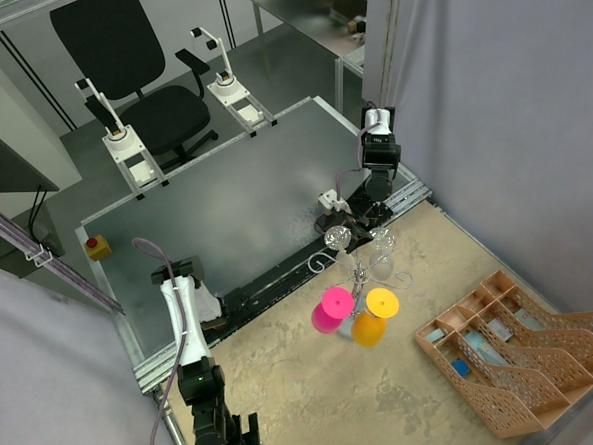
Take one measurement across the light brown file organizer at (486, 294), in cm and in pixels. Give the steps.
Real span ≈ 35.5 cm
Edges: (462, 396), (562, 313)
Span in pixels = √((562 − 462)² + (396 − 313)²) = 130 px
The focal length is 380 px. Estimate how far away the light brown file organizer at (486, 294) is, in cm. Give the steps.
Distance from the camera = focal length × real span ÷ span in pixels = 380 × 35.5 ÷ 130 = 103.8 cm
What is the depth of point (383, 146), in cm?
85.3
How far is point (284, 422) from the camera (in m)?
1.069
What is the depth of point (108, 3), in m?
1.959
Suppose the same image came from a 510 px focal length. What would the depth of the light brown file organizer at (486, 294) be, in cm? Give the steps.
Distance from the camera = focal length × real span ÷ span in pixels = 510 × 35.5 ÷ 130 = 139.3 cm
